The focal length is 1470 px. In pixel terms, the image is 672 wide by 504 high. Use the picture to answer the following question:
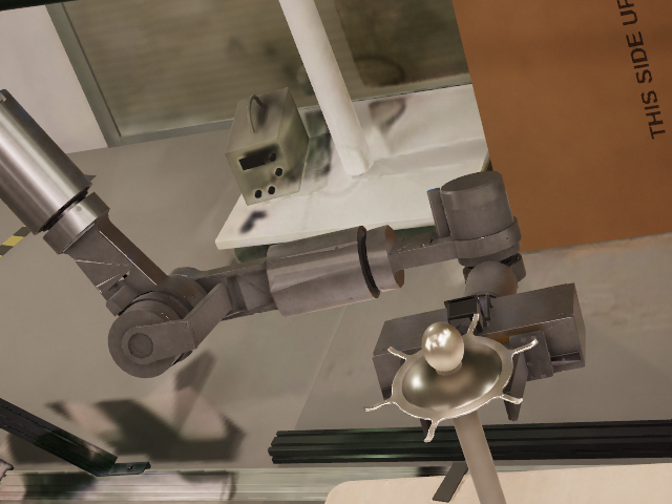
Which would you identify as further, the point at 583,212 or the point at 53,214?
the point at 583,212

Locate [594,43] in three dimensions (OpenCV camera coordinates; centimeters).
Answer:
(47.9, -38.6, 271.8)

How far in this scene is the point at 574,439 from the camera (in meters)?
2.465

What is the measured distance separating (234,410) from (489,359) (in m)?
1.896

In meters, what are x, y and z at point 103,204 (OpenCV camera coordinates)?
(-0.219, -0.045, 1.379)

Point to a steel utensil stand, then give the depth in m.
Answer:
(455, 380), 1.028 m

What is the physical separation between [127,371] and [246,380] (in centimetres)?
163.8

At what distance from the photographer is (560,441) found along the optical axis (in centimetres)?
246.2

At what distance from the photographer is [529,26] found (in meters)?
2.729

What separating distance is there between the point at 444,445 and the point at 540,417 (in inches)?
7.11

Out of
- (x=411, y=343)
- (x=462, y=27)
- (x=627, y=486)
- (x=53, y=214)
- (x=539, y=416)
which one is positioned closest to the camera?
(x=411, y=343)

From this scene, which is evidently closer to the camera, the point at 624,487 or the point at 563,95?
the point at 624,487

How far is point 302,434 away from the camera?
106.64 inches

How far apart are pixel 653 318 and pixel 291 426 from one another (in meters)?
0.709

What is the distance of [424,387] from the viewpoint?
3.393ft

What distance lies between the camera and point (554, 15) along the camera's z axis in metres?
2.703

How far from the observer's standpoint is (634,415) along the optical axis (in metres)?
2.512

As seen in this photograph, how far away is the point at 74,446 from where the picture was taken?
109.43 inches
